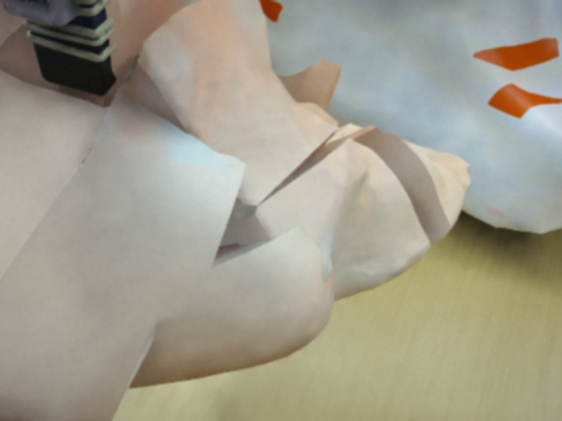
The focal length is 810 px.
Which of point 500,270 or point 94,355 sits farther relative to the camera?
point 500,270

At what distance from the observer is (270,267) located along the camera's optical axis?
0.219 m

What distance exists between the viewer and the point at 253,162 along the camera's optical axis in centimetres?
22.7

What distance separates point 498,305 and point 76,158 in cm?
30.7

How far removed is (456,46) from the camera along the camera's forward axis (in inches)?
19.32

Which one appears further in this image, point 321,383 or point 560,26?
point 560,26

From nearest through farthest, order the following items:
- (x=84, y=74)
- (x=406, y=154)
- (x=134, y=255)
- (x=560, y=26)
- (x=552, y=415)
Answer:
(x=134, y=255) → (x=84, y=74) → (x=406, y=154) → (x=552, y=415) → (x=560, y=26)

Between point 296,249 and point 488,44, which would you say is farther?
point 488,44

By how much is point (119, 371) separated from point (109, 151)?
0.194 ft

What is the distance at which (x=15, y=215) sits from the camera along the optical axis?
22.2cm

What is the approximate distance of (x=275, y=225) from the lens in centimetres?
22.6

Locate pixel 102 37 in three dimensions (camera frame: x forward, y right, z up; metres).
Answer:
(0.222, -0.049, 0.047)

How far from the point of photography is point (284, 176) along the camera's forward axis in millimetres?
230

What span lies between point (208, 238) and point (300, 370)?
0.240m

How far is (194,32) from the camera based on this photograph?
226 millimetres

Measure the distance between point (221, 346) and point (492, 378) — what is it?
0.251m

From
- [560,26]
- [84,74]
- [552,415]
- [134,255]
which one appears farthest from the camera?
[560,26]

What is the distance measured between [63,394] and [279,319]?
0.202 ft

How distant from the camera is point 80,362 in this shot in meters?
0.216

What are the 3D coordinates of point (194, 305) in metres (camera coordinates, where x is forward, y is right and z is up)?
(0.215, -0.023, -0.025)

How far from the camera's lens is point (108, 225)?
0.213 meters

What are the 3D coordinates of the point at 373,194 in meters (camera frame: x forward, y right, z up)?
(0.253, 0.029, 0.005)

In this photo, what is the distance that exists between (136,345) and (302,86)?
0.120 m
